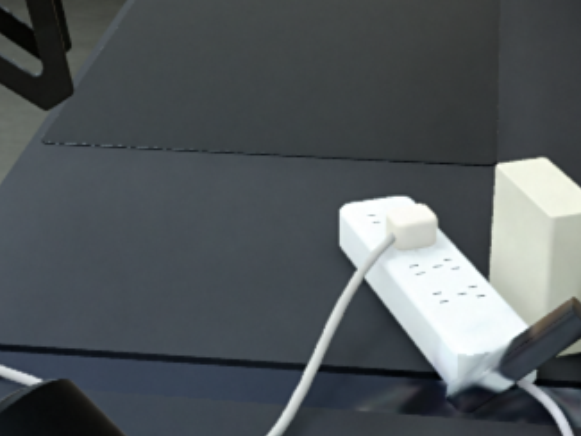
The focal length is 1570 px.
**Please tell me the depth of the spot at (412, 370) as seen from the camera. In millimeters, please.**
1073mm.

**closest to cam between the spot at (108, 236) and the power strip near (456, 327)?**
The power strip near (456, 327).

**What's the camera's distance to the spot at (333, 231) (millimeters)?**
1260mm.

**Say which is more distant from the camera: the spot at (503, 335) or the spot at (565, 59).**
The spot at (565, 59).

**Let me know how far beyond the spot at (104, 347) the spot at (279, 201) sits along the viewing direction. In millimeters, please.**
210mm.

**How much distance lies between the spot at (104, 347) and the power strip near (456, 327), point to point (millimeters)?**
246mm.

